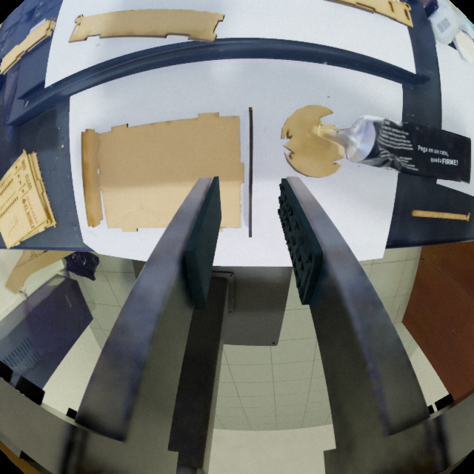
Need the left-right offset of the round tan wooden disc at x=304, y=155 wrt the fingertips. Tell me briefly.
Probably 1.6 inches right.
Distance the end effector must still advance to draw even with the round tan wooden disc at x=304, y=155? Answer in a sentence.
It's 2.7 inches.
In which direction and by how much should the end effector translate sideways to align with the spot at pixel x=383, y=233? Tell me briefly.
Best guess: 4.9 inches right.
Am I, at my fingertips, closer than 5 inches to the engraved wooden panel at x=21, y=181? Yes or no?
No.
